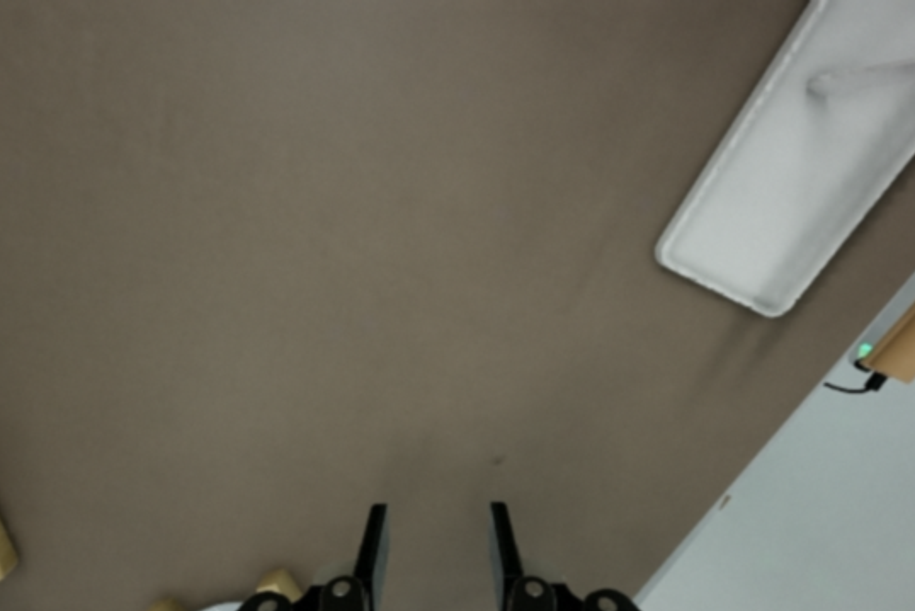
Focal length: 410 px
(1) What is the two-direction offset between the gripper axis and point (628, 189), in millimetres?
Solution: right 112 mm; up 138 mm
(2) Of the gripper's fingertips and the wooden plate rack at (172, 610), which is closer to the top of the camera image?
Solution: the gripper's fingertips
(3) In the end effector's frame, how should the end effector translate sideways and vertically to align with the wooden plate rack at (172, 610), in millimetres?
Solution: left 232 mm; down 202 mm
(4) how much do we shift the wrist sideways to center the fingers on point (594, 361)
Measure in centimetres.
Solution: right 10.9 cm
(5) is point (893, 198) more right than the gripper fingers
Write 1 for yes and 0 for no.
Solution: 1
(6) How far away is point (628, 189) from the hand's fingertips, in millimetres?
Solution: 213 mm
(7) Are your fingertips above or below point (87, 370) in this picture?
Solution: below
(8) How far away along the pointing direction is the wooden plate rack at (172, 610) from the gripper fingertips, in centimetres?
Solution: 14.7 cm
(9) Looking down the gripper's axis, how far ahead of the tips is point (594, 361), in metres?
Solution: 0.138 m
